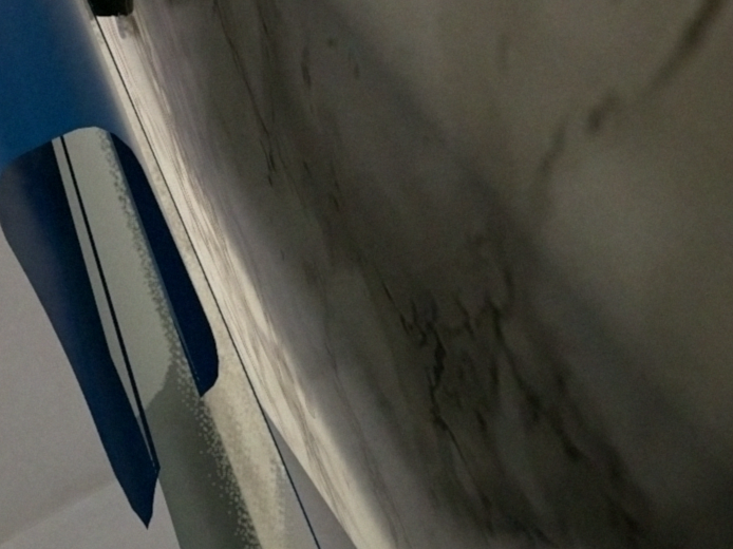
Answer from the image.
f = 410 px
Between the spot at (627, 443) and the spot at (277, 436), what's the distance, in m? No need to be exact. Around 0.57 m
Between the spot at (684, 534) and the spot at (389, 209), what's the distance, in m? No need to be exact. Around 0.06 m
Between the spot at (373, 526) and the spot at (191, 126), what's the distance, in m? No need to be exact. Around 0.24 m
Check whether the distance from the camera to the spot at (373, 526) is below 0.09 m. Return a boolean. False
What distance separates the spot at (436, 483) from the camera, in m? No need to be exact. Around 0.11 m
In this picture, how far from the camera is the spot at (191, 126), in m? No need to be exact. Around 0.22 m
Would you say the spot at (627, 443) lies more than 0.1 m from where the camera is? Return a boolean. False
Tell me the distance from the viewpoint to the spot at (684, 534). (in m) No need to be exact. Around 0.05 m
